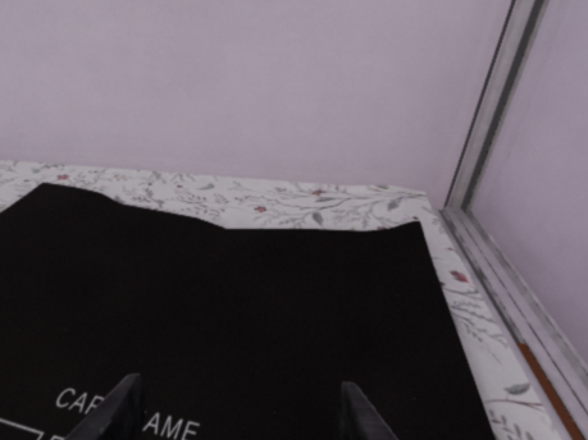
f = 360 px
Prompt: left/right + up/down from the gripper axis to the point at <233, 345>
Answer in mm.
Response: Shift 13 millimetres left and 122 millimetres down.

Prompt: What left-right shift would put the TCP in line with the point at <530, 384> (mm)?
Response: My estimate is 197 millimetres right.

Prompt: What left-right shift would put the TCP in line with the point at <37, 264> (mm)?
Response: My estimate is 207 millimetres left.

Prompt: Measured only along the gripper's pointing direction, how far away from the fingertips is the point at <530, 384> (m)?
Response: Roughly 0.121 metres.

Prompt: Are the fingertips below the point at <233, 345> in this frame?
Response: Yes.

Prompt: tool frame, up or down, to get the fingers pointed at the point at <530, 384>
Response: It's down in the gripper's frame.

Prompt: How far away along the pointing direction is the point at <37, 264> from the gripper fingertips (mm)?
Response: That'd be 213 millimetres.

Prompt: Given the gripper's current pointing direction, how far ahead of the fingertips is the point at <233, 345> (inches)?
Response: About 5.2 inches.

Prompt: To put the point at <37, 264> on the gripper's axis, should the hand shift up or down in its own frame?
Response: Move down.

